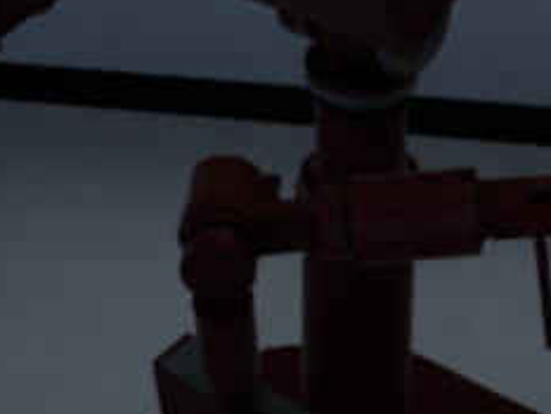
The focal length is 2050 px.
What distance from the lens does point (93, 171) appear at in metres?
3.616

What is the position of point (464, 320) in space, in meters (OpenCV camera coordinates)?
(0.298, 0.179, 3.260)

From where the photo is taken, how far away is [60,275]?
336.4cm

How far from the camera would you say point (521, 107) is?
3631mm

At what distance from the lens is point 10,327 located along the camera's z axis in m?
3.251

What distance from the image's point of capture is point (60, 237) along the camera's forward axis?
3452 mm

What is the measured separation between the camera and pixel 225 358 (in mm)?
1570

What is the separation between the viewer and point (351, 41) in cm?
215.0

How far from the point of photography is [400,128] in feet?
7.371

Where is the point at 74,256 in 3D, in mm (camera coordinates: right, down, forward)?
(-335, 83, 3407)

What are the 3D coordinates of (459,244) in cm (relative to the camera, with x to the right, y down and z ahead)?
(13.4, 2.8, 150.5)

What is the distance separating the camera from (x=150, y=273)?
3.368m
